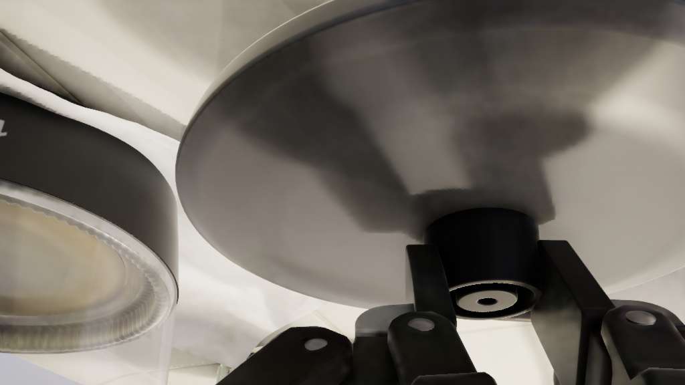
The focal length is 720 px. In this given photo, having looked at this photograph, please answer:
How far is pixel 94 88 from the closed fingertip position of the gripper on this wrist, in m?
0.145

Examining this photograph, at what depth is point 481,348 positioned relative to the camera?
437 mm

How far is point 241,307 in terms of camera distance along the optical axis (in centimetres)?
37.5

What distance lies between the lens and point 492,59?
123 mm

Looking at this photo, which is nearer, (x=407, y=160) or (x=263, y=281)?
(x=407, y=160)

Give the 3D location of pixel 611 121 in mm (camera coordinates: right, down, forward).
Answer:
(50, -13, 134)

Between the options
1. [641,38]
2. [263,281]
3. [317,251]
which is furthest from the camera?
[263,281]

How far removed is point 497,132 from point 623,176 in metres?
0.033

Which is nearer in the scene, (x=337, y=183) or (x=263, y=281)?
(x=337, y=183)

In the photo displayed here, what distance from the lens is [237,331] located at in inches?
15.53

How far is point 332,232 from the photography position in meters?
0.174

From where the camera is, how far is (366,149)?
0.466 ft

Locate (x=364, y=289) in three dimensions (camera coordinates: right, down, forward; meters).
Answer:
(0.006, 0.028, 0.205)

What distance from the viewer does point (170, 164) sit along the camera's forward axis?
0.263 meters

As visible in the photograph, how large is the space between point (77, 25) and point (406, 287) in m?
0.127

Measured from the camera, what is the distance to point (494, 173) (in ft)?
0.490

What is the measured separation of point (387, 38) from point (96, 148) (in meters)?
0.146

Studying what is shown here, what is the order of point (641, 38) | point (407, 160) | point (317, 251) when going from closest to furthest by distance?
point (641, 38) → point (407, 160) → point (317, 251)

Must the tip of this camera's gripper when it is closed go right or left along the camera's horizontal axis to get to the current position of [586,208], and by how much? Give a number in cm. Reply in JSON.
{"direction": "right", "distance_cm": 2.2}

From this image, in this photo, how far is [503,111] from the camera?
131mm

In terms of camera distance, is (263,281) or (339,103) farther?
(263,281)

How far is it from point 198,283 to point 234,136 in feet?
0.734

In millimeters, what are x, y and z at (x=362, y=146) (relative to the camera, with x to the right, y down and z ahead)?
(4, -9, 141)

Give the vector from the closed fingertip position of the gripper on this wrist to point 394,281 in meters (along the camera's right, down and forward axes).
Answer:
(-0.019, 0.003, 0.030)

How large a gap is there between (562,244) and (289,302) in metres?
0.220

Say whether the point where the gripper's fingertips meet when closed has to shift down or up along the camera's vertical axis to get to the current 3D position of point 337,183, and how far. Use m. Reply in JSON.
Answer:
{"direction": "up", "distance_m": 0.023}

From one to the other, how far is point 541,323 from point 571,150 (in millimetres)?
42
